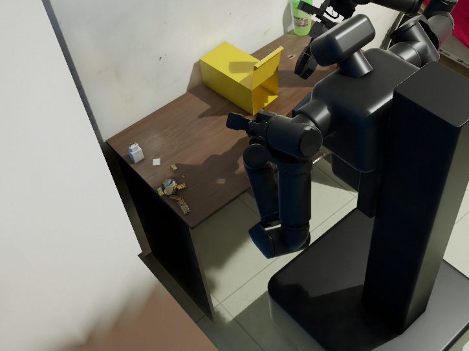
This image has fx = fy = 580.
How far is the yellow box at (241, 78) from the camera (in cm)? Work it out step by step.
Actual span ≈ 29.2 cm
Edge pixels: (202, 75), (278, 81)
Span in pixels = √((278 - 202)² + (81 - 75)²) = 76 px
Distance from the camera = focal length × actual span / span in pixels = 580 × 29.2 / 76 = 222.8 cm
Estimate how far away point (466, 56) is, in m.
2.760
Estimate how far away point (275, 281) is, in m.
2.163
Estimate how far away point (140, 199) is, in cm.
220.7
